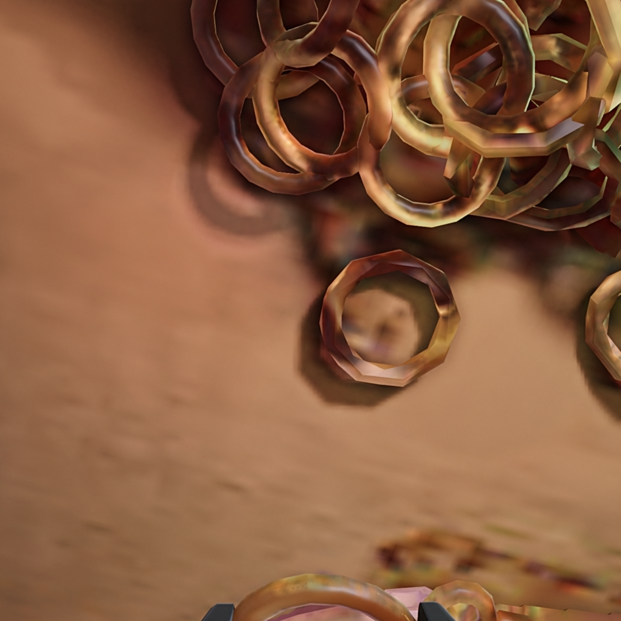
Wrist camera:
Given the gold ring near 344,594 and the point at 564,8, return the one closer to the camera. The gold ring near 344,594.
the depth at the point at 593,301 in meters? 0.136 m.
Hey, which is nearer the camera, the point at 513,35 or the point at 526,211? The point at 513,35.
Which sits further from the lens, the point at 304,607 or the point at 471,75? The point at 304,607.
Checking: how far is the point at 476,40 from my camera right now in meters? 0.117 m.
